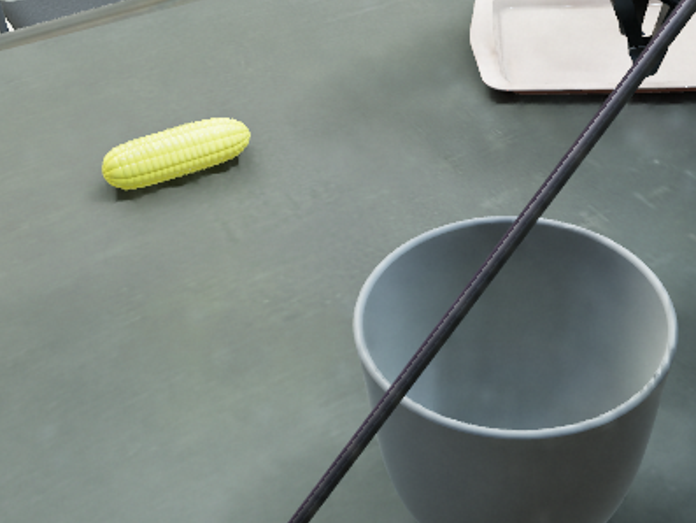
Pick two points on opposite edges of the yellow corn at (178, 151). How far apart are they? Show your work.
Real span ≈ 9.2 cm
Edges: (103, 174), (248, 130)
Span in the image = √((248 - 103)² + (174 - 130)²) = 152 px
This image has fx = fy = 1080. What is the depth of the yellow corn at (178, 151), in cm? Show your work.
Distance from the camera = focal length · real span / span in the image = 1080 · 9.2 / 152 = 65.4 cm
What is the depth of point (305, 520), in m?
0.107
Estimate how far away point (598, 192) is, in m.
0.662
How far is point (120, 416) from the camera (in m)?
0.525
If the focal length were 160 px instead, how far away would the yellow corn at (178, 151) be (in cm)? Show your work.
Distance from the camera = focal length · real span / span in the image = 160 · 9.2 / 152 = 9.7 cm
